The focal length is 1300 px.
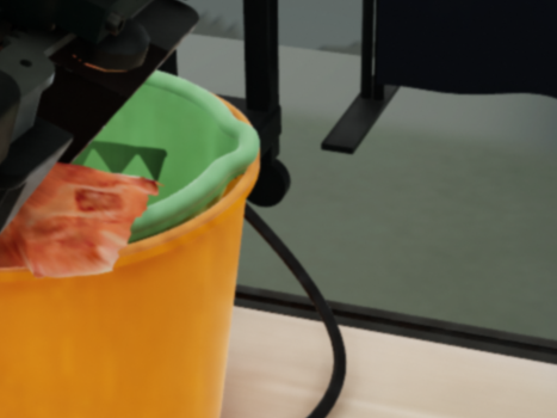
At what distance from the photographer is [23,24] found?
1.047 ft

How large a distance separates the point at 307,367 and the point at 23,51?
0.348 m

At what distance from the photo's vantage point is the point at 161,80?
0.574m

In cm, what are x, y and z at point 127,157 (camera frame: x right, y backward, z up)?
(-6.9, -59.6, 2.4)

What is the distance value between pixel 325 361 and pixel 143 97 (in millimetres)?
159

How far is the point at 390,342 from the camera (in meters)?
0.651

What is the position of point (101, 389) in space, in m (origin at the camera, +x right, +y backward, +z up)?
(-0.067, -0.494, -0.068)

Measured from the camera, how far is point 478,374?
2.056 feet

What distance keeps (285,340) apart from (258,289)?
0.159 feet

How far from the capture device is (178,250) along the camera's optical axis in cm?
47.8

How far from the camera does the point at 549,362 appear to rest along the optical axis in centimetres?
63.4

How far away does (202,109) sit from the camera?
1.826ft

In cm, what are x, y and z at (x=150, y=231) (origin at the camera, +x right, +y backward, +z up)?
(-4.6, -47.0, -0.8)

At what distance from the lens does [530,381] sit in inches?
24.46

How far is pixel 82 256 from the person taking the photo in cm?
36.5
